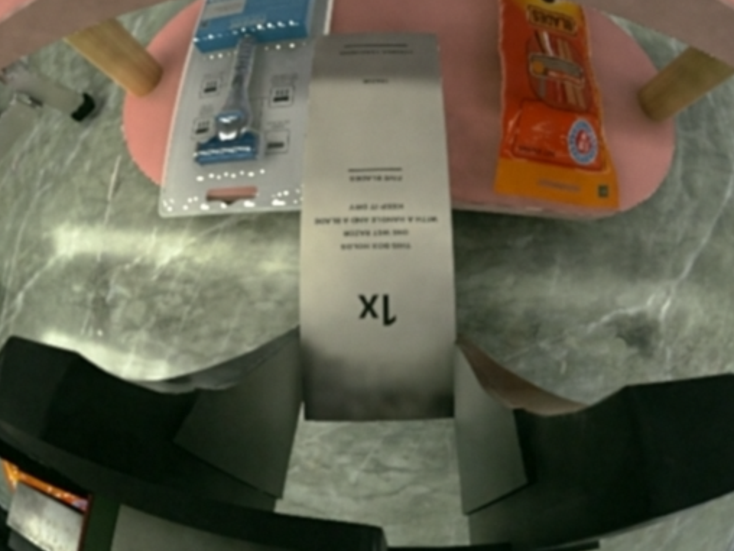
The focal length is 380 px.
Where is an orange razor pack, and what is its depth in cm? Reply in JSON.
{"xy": [567, 152], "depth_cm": 18.8}
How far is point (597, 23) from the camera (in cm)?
21.0
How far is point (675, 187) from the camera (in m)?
0.233
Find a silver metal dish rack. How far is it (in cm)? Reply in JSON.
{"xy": [6, 133], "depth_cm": 15.7}
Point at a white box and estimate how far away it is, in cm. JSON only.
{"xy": [386, 81], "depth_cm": 14.2}
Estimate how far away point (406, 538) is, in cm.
21.8
